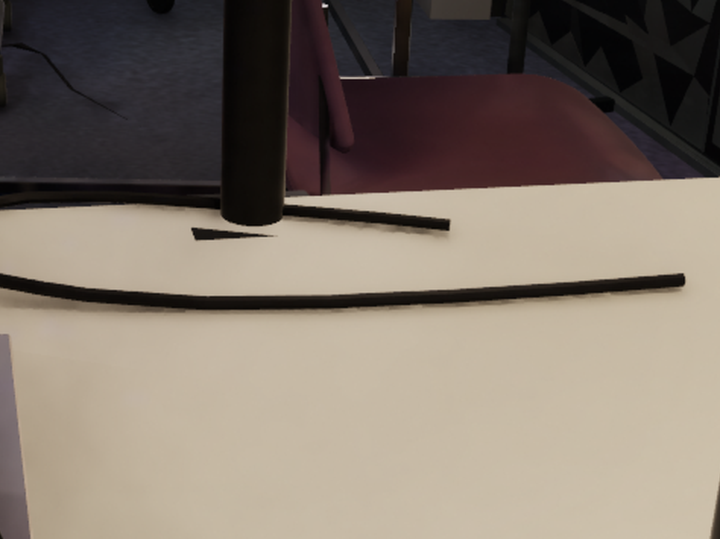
How far away does pixel [237, 521] sit from the point where this was shot? 22.7 inches
Is pixel [564, 181] or pixel [576, 371] the nearer one? pixel [576, 371]
What's the z-distance of pixel [32, 216] from the camera? 32.3 inches
For this image, is pixel [263, 343] less than 20 inches away from the camera? no
Camera-to-pixel [325, 418] range? 25.5 inches
what's the real distance pixel [325, 418] to pixel [237, 521] 3.3 inches
